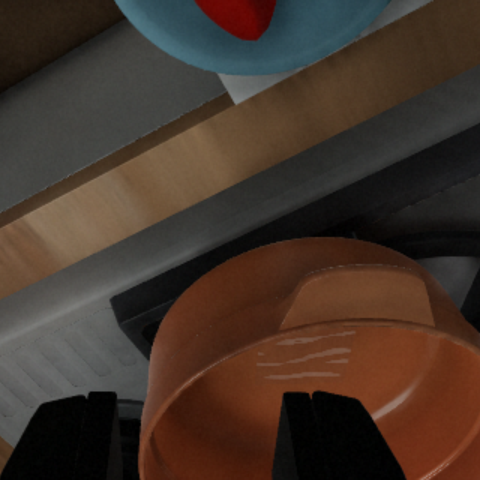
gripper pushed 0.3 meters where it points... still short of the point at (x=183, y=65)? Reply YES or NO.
NO.
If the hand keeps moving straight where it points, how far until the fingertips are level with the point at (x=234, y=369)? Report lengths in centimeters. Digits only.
5.6
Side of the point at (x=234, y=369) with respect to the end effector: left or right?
right
